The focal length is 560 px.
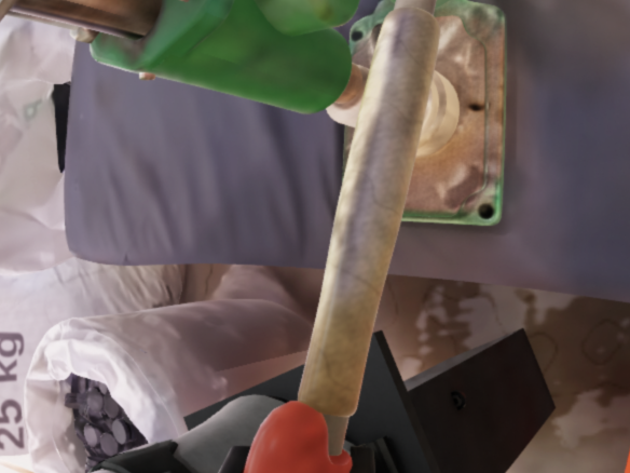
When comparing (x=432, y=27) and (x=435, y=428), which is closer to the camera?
(x=432, y=27)

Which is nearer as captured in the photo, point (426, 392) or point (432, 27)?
point (432, 27)

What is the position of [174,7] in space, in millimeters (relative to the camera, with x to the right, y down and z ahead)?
(-48, -76, 174)

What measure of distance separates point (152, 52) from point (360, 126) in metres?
0.079

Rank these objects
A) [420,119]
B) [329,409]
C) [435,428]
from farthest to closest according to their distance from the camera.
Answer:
[435,428] > [420,119] > [329,409]

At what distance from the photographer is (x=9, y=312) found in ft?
3.366

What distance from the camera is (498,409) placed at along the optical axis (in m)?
0.602

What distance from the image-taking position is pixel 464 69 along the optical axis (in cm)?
33.3

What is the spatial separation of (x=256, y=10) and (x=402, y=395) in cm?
27.5

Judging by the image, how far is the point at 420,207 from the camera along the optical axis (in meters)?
0.351

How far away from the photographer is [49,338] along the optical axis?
2.318 ft

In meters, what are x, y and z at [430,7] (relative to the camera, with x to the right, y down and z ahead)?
(0.035, -0.074, 0.168)

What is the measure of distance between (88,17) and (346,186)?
100 mm

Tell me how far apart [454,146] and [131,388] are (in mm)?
466

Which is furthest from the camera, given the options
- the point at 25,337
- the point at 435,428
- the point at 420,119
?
the point at 25,337

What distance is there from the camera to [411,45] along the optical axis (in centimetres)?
15.7

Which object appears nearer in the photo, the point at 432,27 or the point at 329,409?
the point at 329,409

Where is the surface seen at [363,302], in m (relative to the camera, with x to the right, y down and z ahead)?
(0.012, 0.017, 0.141)

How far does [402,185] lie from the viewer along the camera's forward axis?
0.494 ft

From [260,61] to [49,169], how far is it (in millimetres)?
749

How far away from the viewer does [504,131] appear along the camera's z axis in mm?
327

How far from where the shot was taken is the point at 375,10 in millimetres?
374

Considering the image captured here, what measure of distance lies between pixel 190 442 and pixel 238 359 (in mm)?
415
